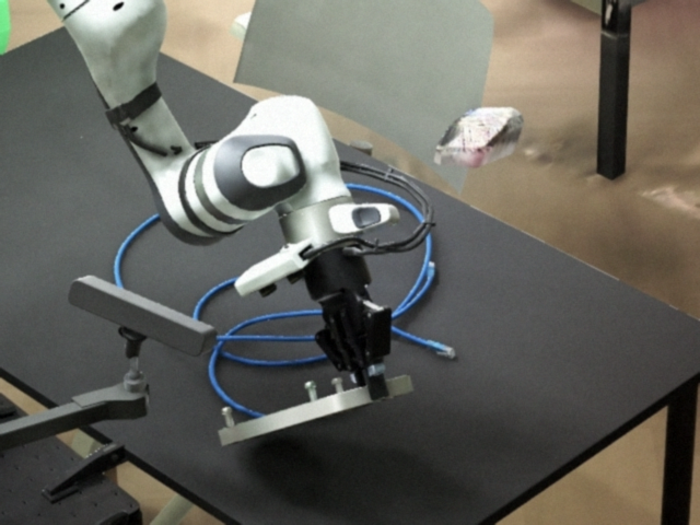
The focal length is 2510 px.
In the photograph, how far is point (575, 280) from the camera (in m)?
3.361

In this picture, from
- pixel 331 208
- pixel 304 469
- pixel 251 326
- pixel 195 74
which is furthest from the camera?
pixel 195 74

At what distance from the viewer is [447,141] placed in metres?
3.778

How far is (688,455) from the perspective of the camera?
131.49 inches

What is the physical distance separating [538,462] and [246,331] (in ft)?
1.515

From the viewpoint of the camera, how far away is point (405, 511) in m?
2.966

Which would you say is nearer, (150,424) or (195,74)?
(150,424)

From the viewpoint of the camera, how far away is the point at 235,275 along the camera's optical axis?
338.9cm

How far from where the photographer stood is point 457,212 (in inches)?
138.06

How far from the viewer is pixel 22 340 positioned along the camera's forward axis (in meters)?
3.273

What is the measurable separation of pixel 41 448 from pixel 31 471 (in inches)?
1.77

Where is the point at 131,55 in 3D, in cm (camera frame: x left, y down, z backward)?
(24.2, -23.0, -278.1)

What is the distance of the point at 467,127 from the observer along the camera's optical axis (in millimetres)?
3807

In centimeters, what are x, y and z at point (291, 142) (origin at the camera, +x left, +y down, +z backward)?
(6.6, -13.5, -282.4)

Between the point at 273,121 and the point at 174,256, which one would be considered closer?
the point at 273,121

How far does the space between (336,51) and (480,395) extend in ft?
3.495

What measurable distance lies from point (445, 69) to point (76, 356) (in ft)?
3.141
